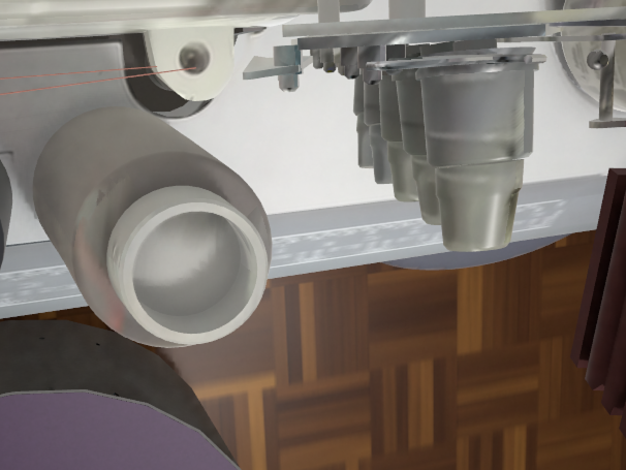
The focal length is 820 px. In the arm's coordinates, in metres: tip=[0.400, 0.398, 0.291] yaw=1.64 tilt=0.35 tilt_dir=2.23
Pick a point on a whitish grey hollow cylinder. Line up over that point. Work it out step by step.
Whitish grey hollow cylinder: pixel (97, 183)
Spot straight below the gripper: (48, 103)
Offset right in the picture ≈ 0.006 m
Offset up in the picture ≈ -0.017 m
Picture right, in the arm's axes = (cos(yaw), sin(yaw)) = (cos(1.64), sin(1.64)) = (-0.069, 0.998)
Picture up, in the arm's axes = (-sin(yaw), cos(yaw)) = (-0.998, -0.069)
Move = offset right × picture right + offset up × picture up = 0.006 × (-0.069, 0.998) + (-0.017) × (-0.998, -0.069) = (0.017, 0.007) m
Target = tip + move = (0.400, 0.398) + (0.017, 0.007) = (0.417, 0.405) m
Distance to move = √(0.017² + 0.007²) = 0.018 m
Lined up to begin with (within 0.02 m)? 0.018 < 0.02, so yes
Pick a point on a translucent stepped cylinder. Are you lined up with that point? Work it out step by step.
Translucent stepped cylinder: pixel (487, 189)
Spot straight below the gripper: (48, 103)
Offset right in the picture ≈ 0.071 m
Offset up in the picture ≈ -0.006 m
Picture right, in the arm's axes = (cos(yaw), sin(yaw)) = (cos(1.64), sin(1.64)) = (-0.069, 0.998)
Picture up, in the arm's axes = (-sin(yaw), cos(yaw)) = (-0.998, -0.069)
Move = offset right × picture right + offset up × picture up = 0.071 × (-0.069, 0.998) + (-0.006) × (-0.998, -0.069) = (0.001, 0.071) m
Target = tip + move = (0.400, 0.398) + (0.001, 0.071) = (0.401, 0.469) m
Distance to move = √(0.001² + 0.071²) = 0.071 m
Lined up (within 0.02 m)? 0.071 ≥ 0.02, so no
